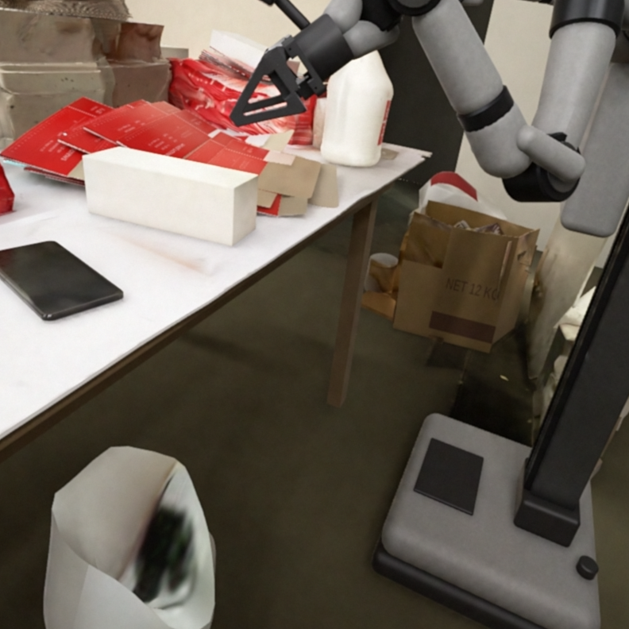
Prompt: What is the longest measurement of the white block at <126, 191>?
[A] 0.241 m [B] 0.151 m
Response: [A]

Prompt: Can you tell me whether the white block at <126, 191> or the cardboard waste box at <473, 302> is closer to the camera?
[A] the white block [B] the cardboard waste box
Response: [A]

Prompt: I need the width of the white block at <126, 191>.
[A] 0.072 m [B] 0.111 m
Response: [B]

